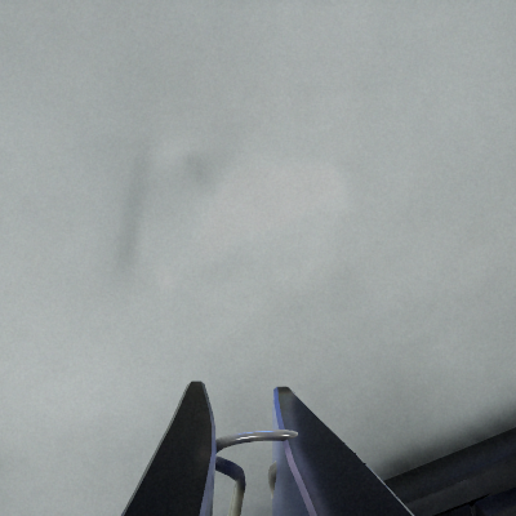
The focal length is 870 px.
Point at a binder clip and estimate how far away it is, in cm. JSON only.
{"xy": [262, 434], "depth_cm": 11.5}
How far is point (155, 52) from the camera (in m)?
0.17
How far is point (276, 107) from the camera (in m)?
0.19
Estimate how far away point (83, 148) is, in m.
0.18
